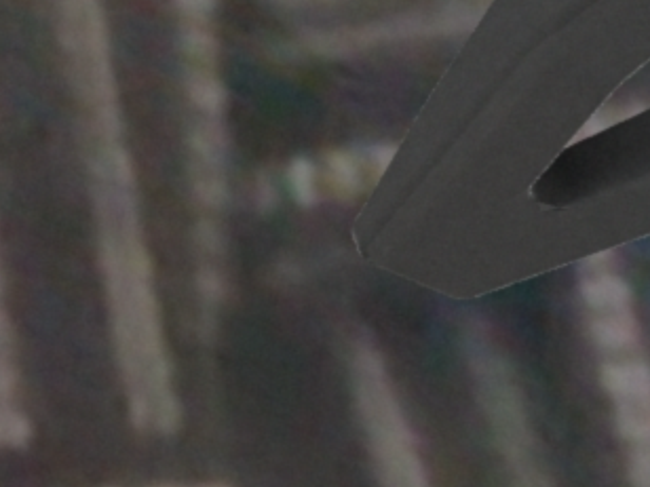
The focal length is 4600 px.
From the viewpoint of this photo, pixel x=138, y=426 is 661 millimeters away.
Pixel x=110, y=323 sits 668 millimeters from the camera.
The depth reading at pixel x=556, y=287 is 684 millimeters.
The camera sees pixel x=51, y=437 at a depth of 658 millimeters.
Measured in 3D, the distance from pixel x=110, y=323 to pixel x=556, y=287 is 68 millimeters.
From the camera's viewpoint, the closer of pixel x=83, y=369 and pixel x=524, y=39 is pixel x=524, y=39.
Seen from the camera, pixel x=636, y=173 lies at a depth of 388 millimeters.
